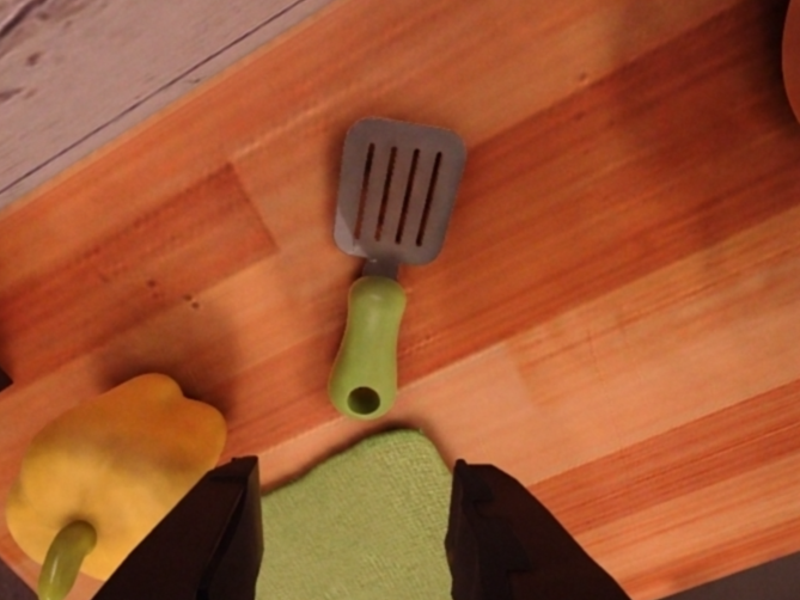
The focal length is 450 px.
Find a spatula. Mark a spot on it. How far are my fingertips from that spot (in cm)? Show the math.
Where the fingertips would meet: at (354, 504), depth ≈ 9.6 cm
Spatula: at (379, 334), depth ≈ 13.1 cm
Ahead = object depth − fingertip depth = 13.1 − 9.6 = 3.5 cm
Right of the fingertips ≈ 0.8 cm
Down from the fingertips ≈ -3.6 cm
Distance = √(ahead² + right² + down²) = √(3.5² + 0.8² + (-3.6)²) = 5.1 cm
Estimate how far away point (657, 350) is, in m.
0.150
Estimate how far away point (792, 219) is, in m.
0.135
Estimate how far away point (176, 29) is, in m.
0.087
